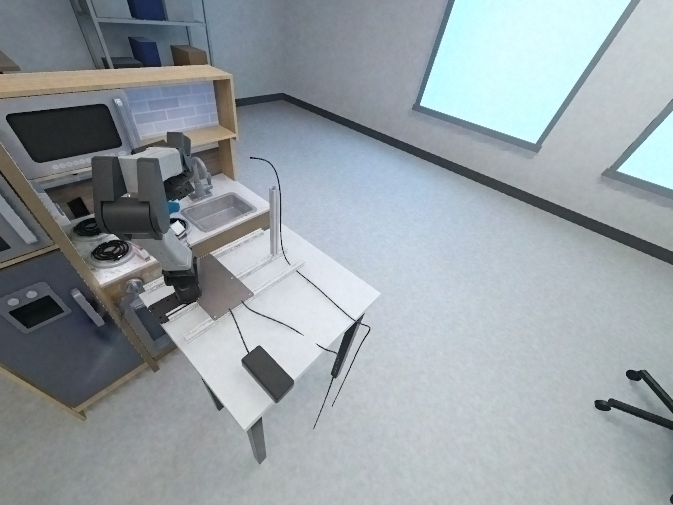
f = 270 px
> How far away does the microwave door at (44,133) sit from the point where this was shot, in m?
Approximately 0.691 metres
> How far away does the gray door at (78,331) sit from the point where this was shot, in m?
Approximately 0.792 metres
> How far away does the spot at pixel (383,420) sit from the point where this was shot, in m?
Approximately 1.187 metres
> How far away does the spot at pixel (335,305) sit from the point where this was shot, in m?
Approximately 0.819 metres
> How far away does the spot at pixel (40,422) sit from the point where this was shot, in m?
Approximately 0.956 metres
